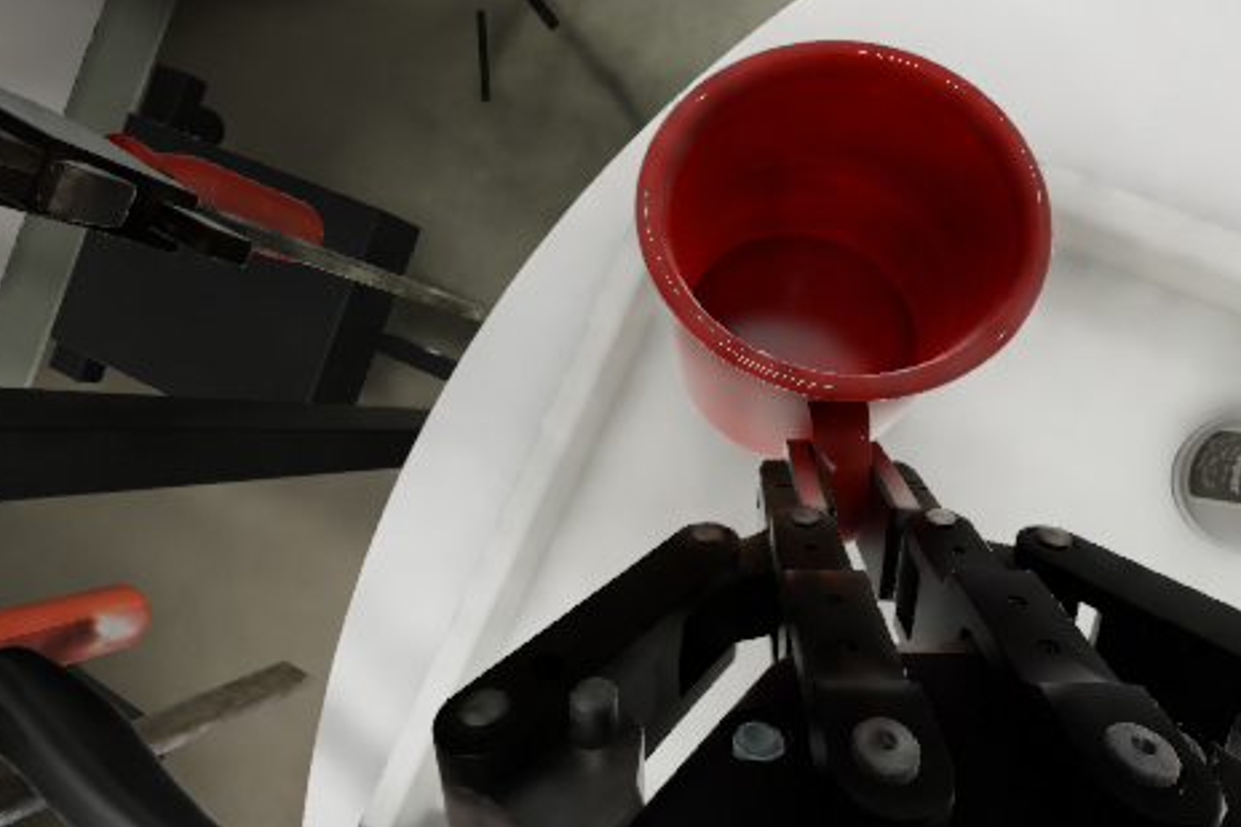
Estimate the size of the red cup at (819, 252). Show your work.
Physical span ≈ 10.5 cm
Endpoints: (698, 407), (959, 75)
Span in the image = √((959 − 698)² + (407 − 75)²) = 422 px
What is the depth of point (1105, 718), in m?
0.071
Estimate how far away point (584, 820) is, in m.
0.074
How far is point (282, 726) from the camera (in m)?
1.126
